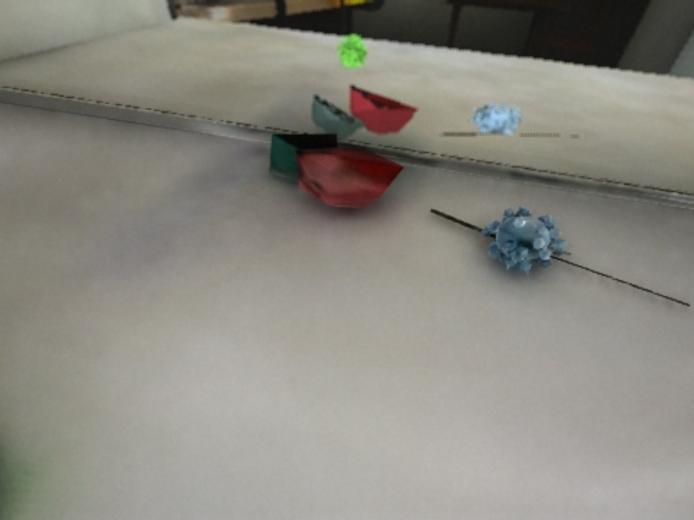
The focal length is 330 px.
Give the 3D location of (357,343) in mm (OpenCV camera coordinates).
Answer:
(6, 36, 143)

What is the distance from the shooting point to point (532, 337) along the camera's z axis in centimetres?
14.5

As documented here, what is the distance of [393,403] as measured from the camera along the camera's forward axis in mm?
124

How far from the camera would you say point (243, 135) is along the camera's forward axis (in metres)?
0.276

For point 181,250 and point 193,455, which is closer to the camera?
point 193,455

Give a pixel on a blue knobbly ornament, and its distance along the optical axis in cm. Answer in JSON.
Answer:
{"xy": [518, 233], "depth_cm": 16.5}

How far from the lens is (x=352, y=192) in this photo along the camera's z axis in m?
0.200

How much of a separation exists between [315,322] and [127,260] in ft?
0.337

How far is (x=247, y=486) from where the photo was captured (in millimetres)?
106

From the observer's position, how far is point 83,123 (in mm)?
291

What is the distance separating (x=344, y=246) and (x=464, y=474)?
0.119m

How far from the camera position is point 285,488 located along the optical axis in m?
0.105

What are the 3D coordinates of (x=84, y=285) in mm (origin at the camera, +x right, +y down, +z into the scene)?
(-120, 12, 165)

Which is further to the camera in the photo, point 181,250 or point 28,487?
point 181,250

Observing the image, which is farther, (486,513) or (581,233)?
(581,233)

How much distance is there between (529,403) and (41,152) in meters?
0.339

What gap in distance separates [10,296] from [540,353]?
23.3 centimetres

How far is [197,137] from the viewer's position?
27.9 cm
